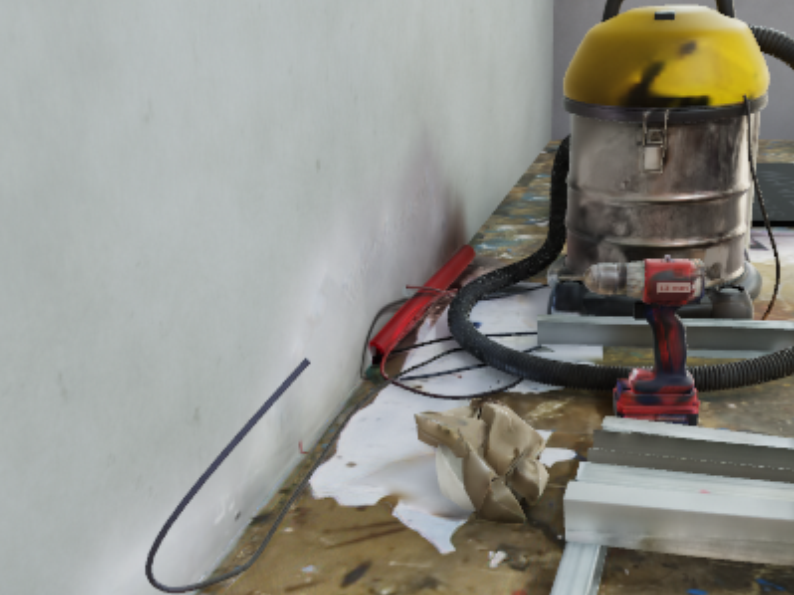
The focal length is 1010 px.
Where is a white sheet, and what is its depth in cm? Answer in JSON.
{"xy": [383, 426], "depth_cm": 147.2}
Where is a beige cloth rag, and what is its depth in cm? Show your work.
Pixel: (488, 434)
Edge pixels: (437, 476), (544, 448)
Span in the image = √((544 − 437)² + (476 − 448)²) = 111 px
Physical span ≈ 13.6 cm
Depth = focal length × physical span ÷ span in the image = 1010 × 13.6 ÷ 111 = 123.7 cm
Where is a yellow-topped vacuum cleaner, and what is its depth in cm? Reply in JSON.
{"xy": [683, 172], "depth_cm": 160.8}
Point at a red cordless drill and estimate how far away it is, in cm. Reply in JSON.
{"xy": [673, 277], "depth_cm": 135.1}
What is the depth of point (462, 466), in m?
1.228
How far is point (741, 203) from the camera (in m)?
1.678
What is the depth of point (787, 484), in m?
1.084
